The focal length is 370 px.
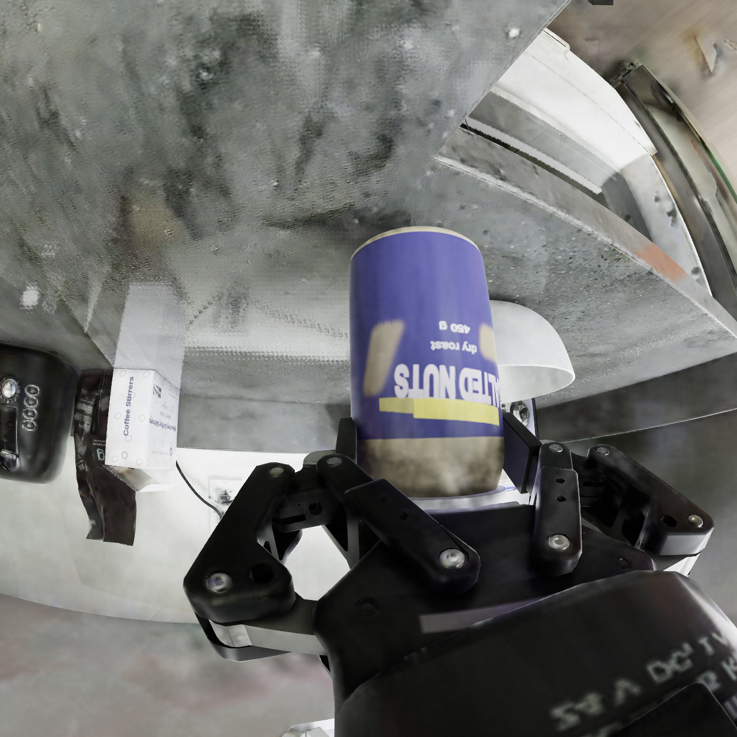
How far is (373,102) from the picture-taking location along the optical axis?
0.383 ft

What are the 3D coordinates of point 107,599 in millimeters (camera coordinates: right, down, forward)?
(-510, 451, 496)

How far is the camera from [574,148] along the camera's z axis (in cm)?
53.8

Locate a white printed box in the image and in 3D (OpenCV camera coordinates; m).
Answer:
(151, 413), at (-0.309, 0.064, 0.463)

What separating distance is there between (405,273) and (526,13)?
4.40 inches

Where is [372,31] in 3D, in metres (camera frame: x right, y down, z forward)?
(0.001, -0.110, 0.086)

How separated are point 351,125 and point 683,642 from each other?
0.173m

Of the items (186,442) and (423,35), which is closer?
(423,35)

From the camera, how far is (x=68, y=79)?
7.6cm

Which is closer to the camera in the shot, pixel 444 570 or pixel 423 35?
pixel 444 570

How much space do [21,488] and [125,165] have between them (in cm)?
75.2

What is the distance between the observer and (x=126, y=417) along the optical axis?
44.4 centimetres

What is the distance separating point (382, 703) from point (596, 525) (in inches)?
4.43

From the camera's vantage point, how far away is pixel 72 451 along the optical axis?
549 millimetres

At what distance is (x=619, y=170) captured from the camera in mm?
628

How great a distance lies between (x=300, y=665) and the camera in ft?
1.466

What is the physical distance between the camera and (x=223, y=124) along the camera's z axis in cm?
12.0

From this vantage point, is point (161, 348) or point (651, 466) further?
point (651, 466)
